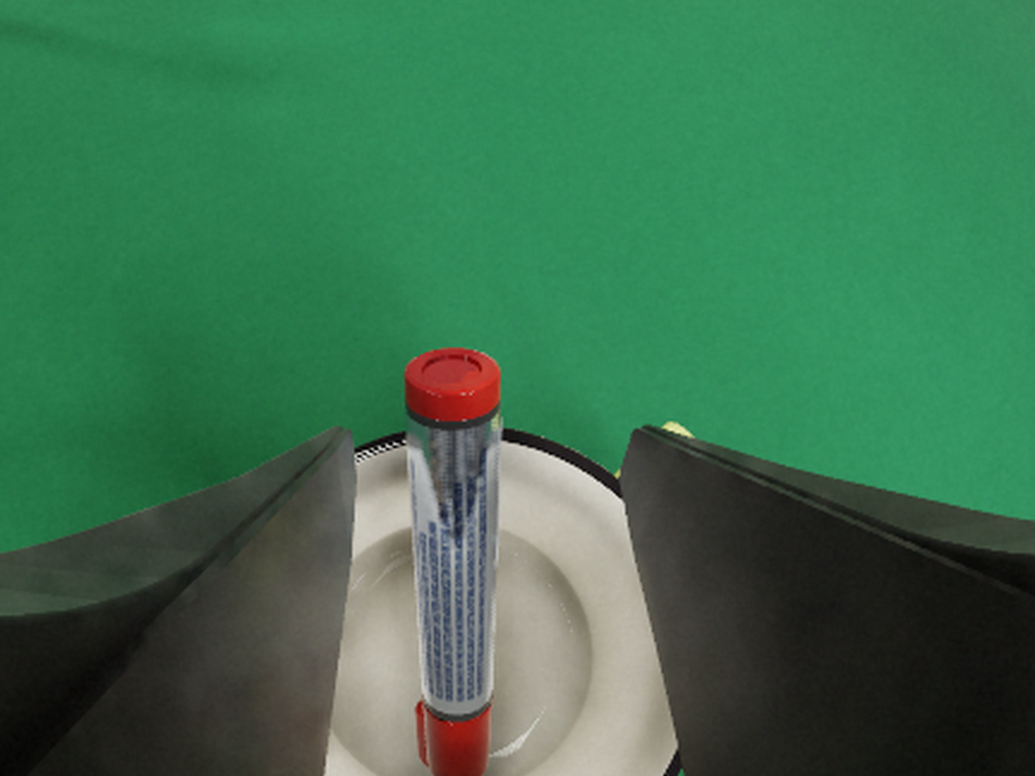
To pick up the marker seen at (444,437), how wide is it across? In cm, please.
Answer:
1.6 centimetres.
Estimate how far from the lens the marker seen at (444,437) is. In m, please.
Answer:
0.128 metres.
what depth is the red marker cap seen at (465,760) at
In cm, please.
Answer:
17.8 centimetres.
